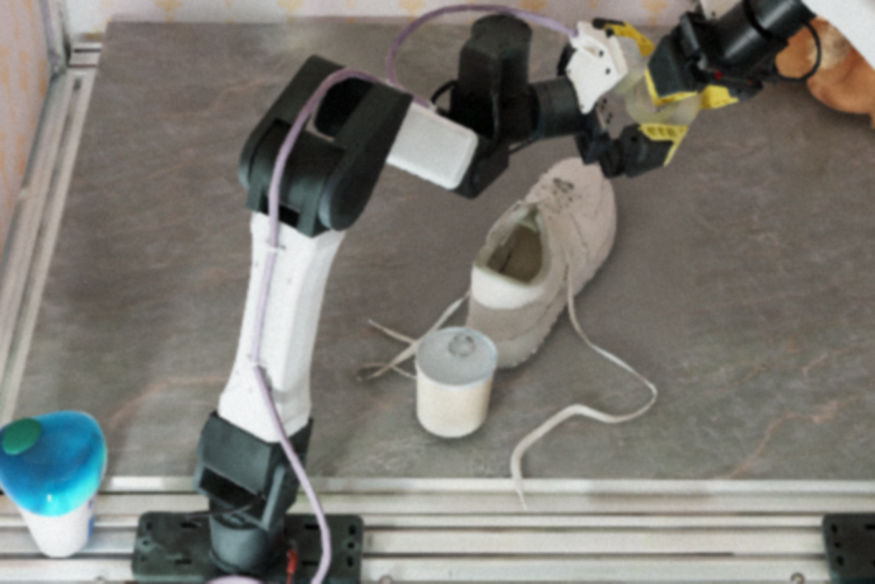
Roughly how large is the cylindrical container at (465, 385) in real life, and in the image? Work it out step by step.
True span ≈ 10.3 cm
Edges: (456, 326), (456, 437)
Apparent span = 437 − 326 = 111 px
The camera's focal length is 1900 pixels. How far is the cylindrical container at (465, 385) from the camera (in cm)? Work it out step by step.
Distance from the camera = focal length × true span / apparent span = 1900 × 10.3 / 111 = 176.3 cm
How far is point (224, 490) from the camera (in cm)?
161.8
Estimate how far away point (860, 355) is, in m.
1.864
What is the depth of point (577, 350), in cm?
186.6
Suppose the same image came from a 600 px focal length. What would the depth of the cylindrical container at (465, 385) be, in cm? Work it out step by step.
Distance from the camera = focal length × true span / apparent span = 600 × 10.3 / 111 = 55.7 cm
